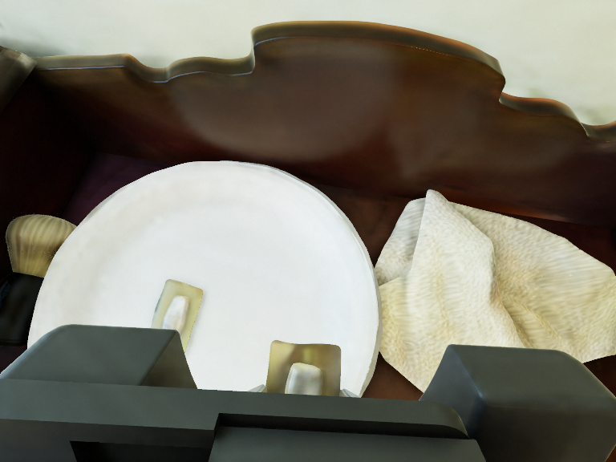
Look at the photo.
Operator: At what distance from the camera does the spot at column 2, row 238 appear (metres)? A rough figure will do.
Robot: The camera is 0.26 metres from the spot at column 2, row 238.
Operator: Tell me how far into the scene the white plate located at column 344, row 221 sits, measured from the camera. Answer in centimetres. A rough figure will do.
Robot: Around 28 centimetres.
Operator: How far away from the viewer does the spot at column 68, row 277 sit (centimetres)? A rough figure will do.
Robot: Approximately 25 centimetres.
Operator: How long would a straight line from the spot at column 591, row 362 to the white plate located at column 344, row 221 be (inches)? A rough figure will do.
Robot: Roughly 9 inches.
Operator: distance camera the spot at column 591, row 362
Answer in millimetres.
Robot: Close to 269 millimetres.
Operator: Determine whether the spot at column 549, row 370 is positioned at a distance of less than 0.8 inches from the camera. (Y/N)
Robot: N
